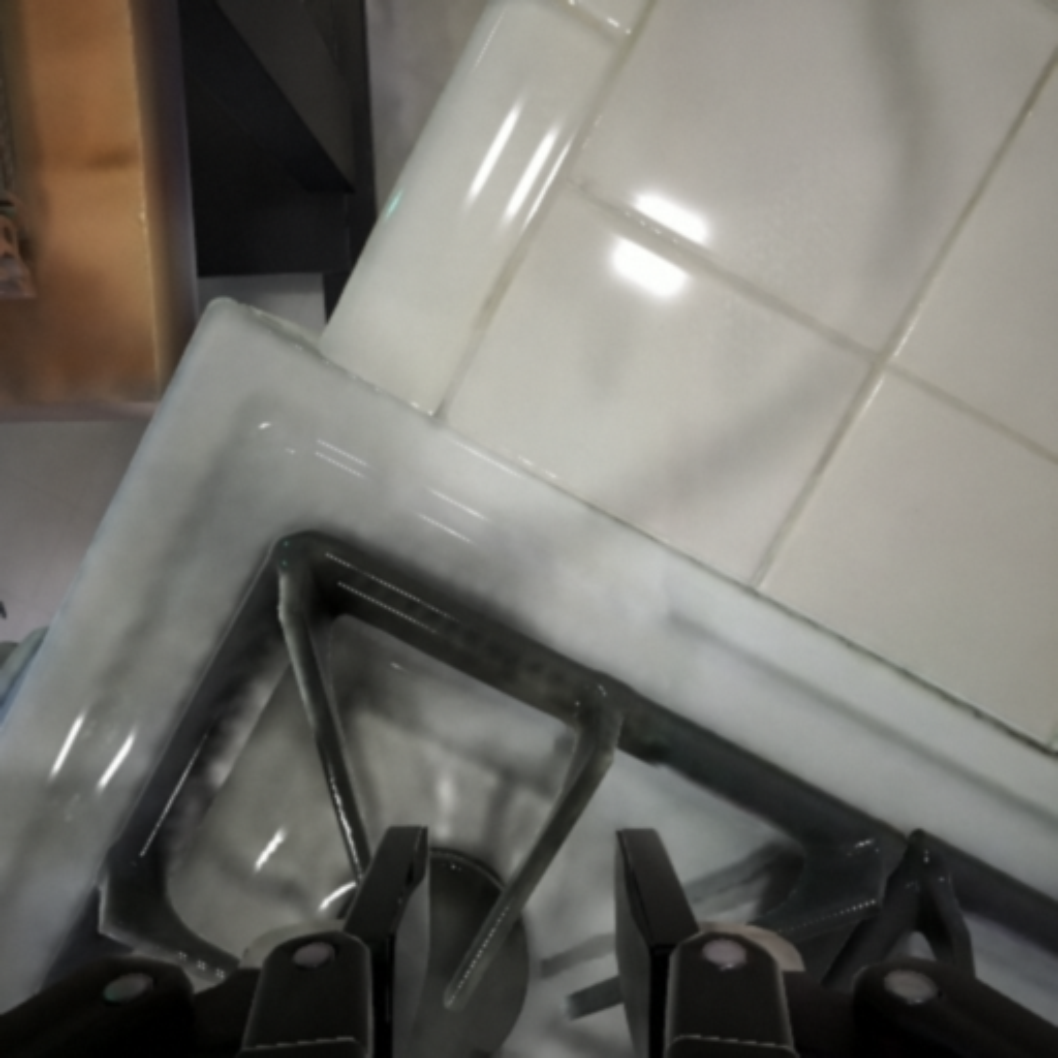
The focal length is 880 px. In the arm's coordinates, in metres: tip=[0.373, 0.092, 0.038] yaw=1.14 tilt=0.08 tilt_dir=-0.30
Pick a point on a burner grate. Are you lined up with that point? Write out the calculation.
Burner grate: pixel (344, 575)
Spot straight below the gripper: (522, 651)
Gap right in the picture ≈ -0.055 m
Gap up in the picture ≈ 0.026 m
Picture right, in the arm's axes = (cos(yaw), sin(yaw)) = (cos(1.14), sin(1.14)) = (0.418, 0.909)
Picture up, in the arm's axes = (-sin(yaw), cos(yaw)) = (-0.909, 0.418)
Move = gap right × picture right + gap up × picture up = -0.055 × (0.418, 0.909) + 0.026 × (-0.909, 0.418) = (-0.047, -0.039) m
Goal = tip + move = (0.373, 0.092) + (-0.047, -0.039) = (0.326, 0.053) m
Distance to move = √((-0.047)² + (-0.039)²) = 0.061 m
Lined up (within 0.02 m)? 0.061 ≥ 0.02, so no
